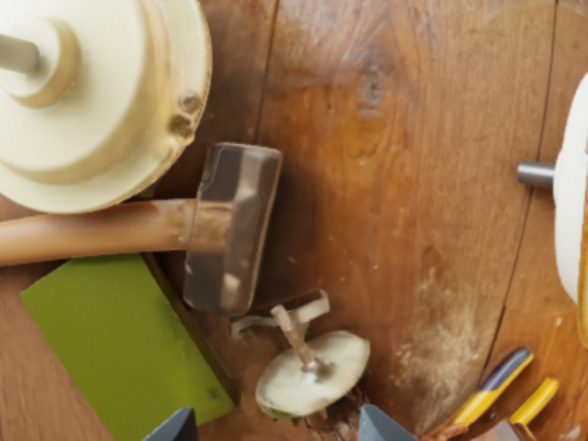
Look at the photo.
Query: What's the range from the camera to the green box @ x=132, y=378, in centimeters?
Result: 31.5 cm, roughly.
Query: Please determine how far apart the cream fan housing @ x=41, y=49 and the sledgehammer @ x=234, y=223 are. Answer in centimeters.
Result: It comes to 14.3 cm.
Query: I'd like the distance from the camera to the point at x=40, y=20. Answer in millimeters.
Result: Roughly 211 mm.
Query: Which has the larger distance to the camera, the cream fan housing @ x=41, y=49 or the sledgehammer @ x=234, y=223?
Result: That would be the sledgehammer.
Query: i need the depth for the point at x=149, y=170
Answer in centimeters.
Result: Its depth is about 26.0 cm.
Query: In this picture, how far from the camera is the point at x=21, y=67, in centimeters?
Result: 20.5 cm from the camera.
